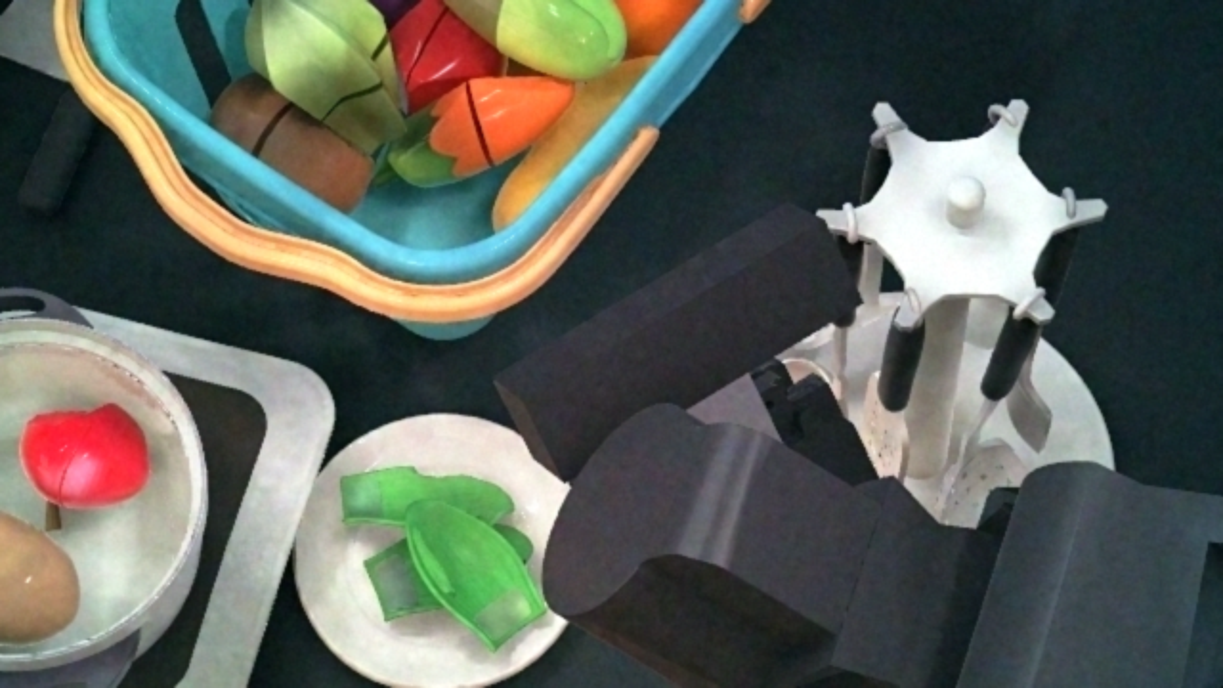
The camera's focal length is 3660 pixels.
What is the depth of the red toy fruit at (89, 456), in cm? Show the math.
Physical size ≈ 4.0 cm
Edge pixels: (29, 480), (144, 436)
Size in the image = √((144 − 29)² + (480 − 436)²) = 123 px
Distance from the camera = focal length × physical size ÷ size in the image = 3660 × 4.0 ÷ 123 = 119.0 cm
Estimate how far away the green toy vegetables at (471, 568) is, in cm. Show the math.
Physical size ≈ 5.5 cm
Edge pixels: (418, 500), (519, 630)
Size in the image = √((519 − 418)² + (630 − 500)²) = 165 px
Distance from the camera = focal length × physical size ÷ size in the image = 3660 × 5.5 ÷ 165 = 122.0 cm
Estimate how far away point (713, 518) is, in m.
0.834
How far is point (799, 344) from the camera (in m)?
1.219
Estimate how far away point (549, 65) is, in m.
1.246
